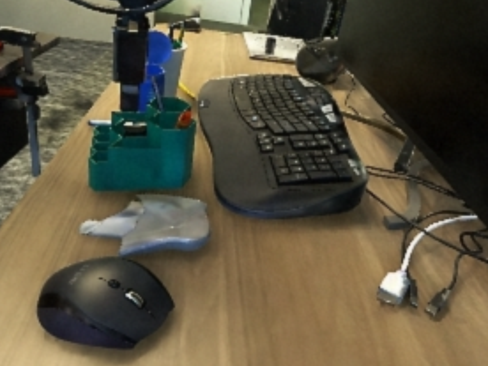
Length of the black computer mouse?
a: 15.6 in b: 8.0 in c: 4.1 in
c
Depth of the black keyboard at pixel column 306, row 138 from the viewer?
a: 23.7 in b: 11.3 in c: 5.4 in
a
